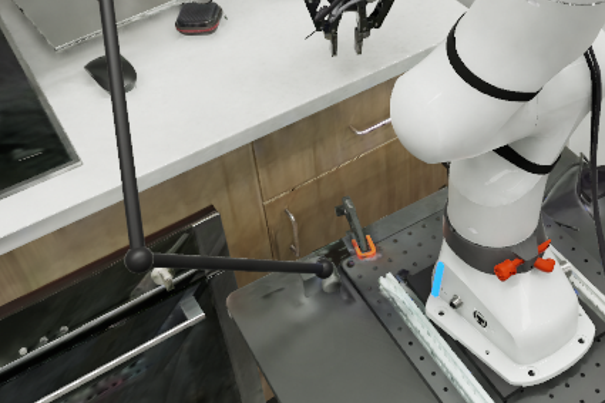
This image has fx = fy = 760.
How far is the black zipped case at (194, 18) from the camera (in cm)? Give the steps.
Physical size: about 7.6 cm
Edge pixels: (176, 18), (221, 18)
Apparent size = 221 - 176 = 45 px
Distance = focal length * physical size / apparent size = 760 * 7.6 / 45 = 128.4 cm
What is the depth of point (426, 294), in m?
0.999
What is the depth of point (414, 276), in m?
1.021
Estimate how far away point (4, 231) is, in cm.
98.5
